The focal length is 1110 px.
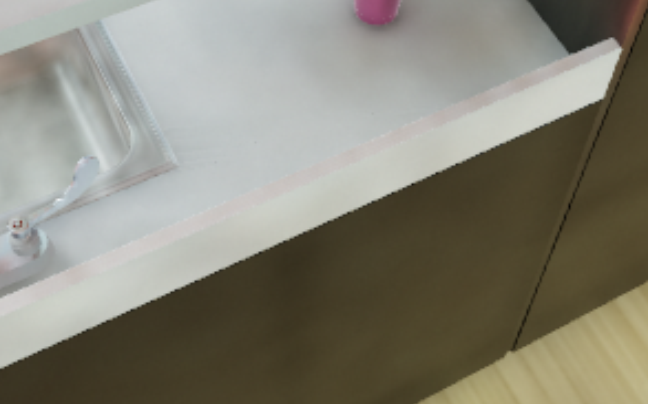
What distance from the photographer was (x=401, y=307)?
1643 millimetres

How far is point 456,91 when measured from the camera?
4.563 feet

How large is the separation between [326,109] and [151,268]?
0.318 meters

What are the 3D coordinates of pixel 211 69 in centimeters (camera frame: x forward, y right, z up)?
(140.2, -14.1, 16.7)

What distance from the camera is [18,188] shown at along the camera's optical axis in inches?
56.83

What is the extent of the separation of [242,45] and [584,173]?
525 mm

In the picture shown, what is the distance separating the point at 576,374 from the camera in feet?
6.947

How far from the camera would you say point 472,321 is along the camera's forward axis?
1857mm

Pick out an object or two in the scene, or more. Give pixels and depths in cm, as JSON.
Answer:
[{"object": "faucet handle", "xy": [87, 166], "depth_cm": 121.4}]

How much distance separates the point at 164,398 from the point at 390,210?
39.5 cm

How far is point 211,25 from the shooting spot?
1.438 meters

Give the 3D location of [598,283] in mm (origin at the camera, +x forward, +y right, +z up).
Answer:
(2051, 511, -154)

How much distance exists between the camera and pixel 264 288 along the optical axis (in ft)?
4.457

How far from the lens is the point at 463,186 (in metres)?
1.400
